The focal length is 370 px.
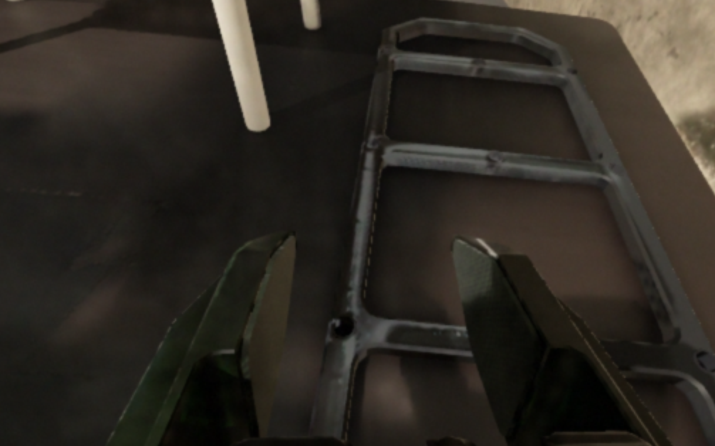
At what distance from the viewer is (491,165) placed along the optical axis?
0.776 feet

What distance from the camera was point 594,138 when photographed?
0.831 feet

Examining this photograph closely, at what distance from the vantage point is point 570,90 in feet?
0.969

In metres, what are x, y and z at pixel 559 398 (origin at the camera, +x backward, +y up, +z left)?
(-0.061, -0.030, -0.034)

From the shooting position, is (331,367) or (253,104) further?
(253,104)

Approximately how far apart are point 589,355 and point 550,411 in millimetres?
15

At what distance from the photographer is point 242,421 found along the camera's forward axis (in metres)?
0.064

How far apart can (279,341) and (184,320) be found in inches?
0.88

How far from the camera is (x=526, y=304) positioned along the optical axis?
2.53 inches

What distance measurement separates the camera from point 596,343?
2.56 inches

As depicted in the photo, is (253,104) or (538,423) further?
(253,104)

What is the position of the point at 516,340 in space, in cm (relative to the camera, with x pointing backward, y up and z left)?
(-6.5, -2.1, -2.9)

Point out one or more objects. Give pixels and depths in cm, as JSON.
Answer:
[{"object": "white shelf rack", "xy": [245, 53], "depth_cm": 22.5}]

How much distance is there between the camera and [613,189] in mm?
224

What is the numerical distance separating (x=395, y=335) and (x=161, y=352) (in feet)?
0.379

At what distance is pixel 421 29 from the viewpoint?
363mm

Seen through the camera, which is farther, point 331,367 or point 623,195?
point 623,195

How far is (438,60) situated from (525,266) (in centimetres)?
28.8
